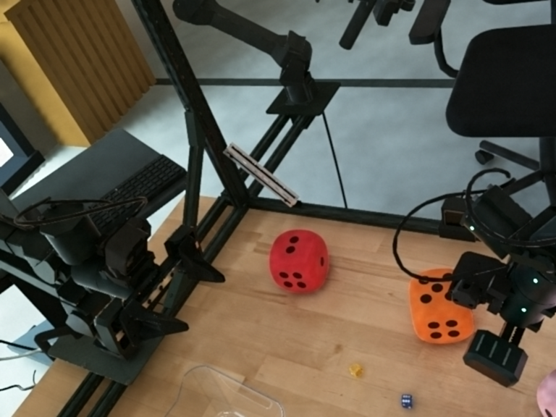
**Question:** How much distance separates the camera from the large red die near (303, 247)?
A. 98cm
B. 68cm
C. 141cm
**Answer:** A.

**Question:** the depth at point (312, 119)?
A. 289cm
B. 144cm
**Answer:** B.

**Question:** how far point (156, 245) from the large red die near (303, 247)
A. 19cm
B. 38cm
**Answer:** B.

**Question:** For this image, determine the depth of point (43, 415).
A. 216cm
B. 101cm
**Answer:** B.

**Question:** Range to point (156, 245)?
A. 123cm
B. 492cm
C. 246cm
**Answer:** A.

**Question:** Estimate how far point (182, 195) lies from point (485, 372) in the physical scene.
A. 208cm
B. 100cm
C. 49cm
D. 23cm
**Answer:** A.

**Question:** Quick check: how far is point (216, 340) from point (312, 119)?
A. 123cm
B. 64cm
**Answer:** B.

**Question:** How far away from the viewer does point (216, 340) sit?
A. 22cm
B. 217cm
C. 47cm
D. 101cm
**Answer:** D.

